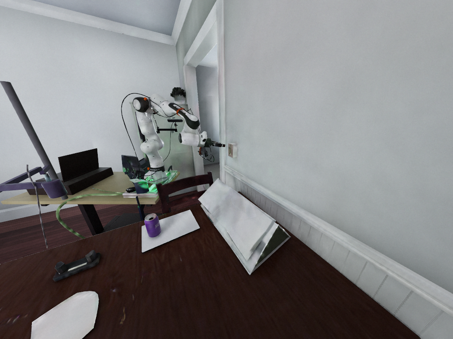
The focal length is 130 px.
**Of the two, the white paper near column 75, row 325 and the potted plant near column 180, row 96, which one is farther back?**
The potted plant.

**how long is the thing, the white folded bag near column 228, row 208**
Around 55.7 cm.

